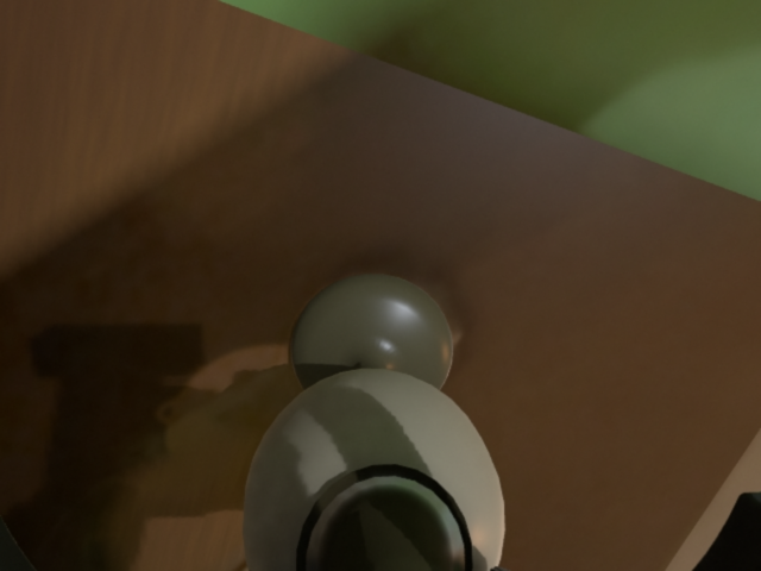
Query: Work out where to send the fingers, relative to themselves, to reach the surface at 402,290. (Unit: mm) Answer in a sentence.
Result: Relative to the gripper's fingertips, the surface at 402,290 is positioned 19mm to the right, 55mm up and 145mm forward.
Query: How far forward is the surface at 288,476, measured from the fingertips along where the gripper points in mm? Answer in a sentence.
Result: The axial distance from the jaws to the surface at 288,476 is 14mm.
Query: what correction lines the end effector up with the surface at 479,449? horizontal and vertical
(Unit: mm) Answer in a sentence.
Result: To aim the arm at the surface at 479,449, jog it 41mm to the right and 23mm up.
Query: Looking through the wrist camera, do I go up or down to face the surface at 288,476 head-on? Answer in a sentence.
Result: To point straight at the surface at 288,476, the robot's hand shifts in its camera picture up.
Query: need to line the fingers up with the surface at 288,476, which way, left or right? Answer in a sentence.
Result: Horizontally, the surface at 288,476 is offset from the gripper to the left.
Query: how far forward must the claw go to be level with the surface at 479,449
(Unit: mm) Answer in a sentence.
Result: Moving straight along its axis, the tool tip reaches the level of the surface at 479,449 after 35mm.
